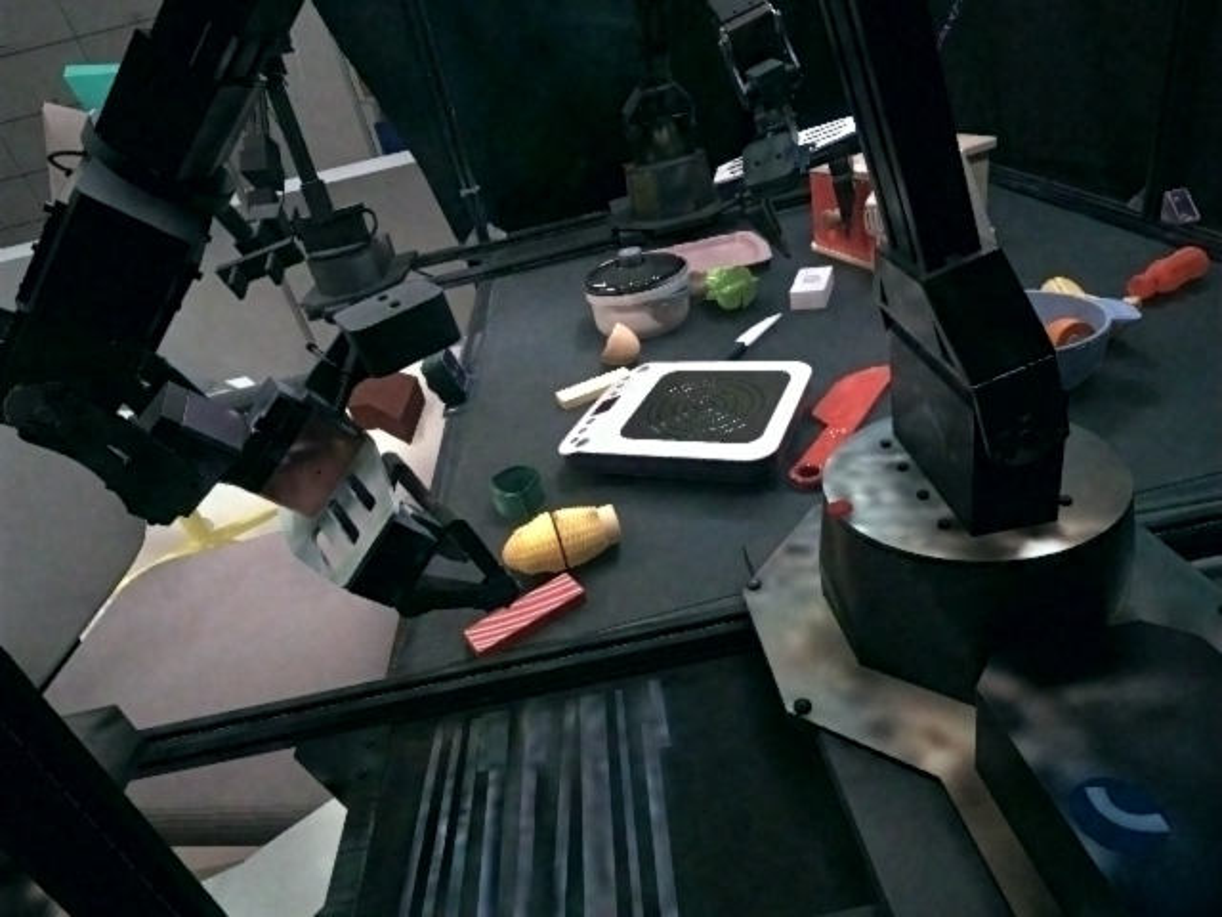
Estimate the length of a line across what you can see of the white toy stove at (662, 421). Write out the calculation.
Real size ≈ 18.0 cm
Edges: (579, 421), (797, 421)
Size in pixels = 797 - 579 = 218 px
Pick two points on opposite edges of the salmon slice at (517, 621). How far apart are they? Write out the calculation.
Real size ≈ 7.6 cm
Edges: (472, 648), (580, 586)
Size in pixels = sqrt((580 - 472)^2 + (648 - 586)^2) = 125 px
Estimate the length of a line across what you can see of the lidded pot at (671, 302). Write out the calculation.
Real size ≈ 10.2 cm
Edges: (596, 319), (687, 300)
Size in pixels = sqrt((687 - 596)^2 + (319 - 300)^2) = 93 px
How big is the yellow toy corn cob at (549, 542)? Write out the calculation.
Real size ≈ 7.9 cm
Edges: (504, 558), (618, 519)
Size in pixels = sqrt((618 - 504)^2 + (558 - 519)^2) = 120 px
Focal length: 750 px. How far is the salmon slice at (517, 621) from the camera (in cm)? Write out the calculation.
Distance from the camera = focal length * real size / size in pixels = 750 * 7.6 / 125 = 45.6 cm
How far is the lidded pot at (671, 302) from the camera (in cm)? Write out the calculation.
Distance from the camera = focal length * real size / size in pixels = 750 * 10.2 / 93 = 82.3 cm
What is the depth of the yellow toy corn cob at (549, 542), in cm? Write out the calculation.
Distance from the camera = focal length * real size / size in pixels = 750 * 7.9 / 120 = 49.4 cm
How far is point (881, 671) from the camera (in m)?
0.342
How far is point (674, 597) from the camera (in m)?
0.464
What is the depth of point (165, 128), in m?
0.235
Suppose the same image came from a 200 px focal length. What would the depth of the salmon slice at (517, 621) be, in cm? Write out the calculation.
Distance from the camera = focal length * real size / size in pixels = 200 * 7.6 / 125 = 12.2 cm
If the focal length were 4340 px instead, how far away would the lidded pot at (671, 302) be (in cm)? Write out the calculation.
Distance from the camera = focal length * real size / size in pixels = 4340 * 10.2 / 93 = 476.0 cm
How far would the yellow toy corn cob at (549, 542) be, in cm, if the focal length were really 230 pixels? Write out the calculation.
Distance from the camera = focal length * real size / size in pixels = 230 * 7.9 / 120 = 15.1 cm
